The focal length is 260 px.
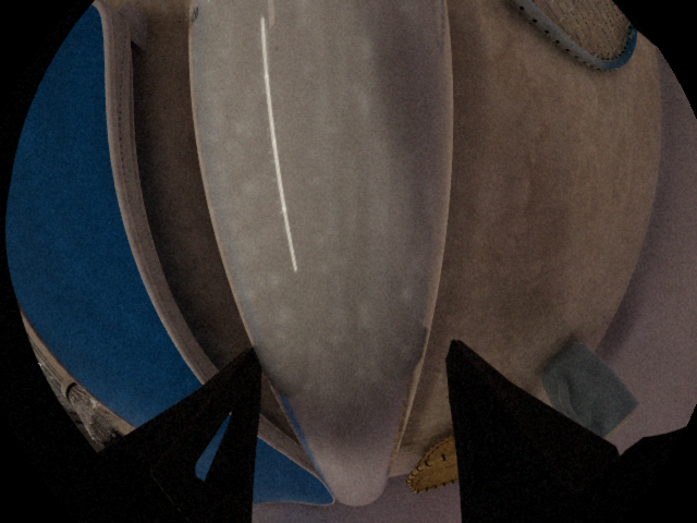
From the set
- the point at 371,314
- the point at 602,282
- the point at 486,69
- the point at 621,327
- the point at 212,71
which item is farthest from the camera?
the point at 621,327

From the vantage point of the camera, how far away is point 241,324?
131 mm

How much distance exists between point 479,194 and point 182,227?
140 millimetres

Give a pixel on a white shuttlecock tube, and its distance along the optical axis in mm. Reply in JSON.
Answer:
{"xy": [365, 182], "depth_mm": 38}

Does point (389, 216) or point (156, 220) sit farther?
point (156, 220)

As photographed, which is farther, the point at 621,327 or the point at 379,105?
the point at 621,327

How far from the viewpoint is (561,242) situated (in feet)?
0.426

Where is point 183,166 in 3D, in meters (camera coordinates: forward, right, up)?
(0.089, -0.070, 0.040)

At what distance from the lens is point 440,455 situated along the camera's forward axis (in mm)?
188

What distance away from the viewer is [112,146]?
54 mm

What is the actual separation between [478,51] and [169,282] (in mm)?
186

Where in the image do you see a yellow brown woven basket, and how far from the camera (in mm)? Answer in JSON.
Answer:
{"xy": [435, 459], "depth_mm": 188}

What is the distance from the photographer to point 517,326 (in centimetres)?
16.2

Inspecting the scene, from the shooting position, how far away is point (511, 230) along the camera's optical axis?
0.121 m

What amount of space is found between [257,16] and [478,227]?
12.4cm

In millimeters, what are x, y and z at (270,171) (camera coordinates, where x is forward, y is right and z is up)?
(37, -12, 14)

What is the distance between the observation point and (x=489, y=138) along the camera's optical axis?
97mm

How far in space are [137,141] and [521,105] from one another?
0.581 ft

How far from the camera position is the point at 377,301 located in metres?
0.050
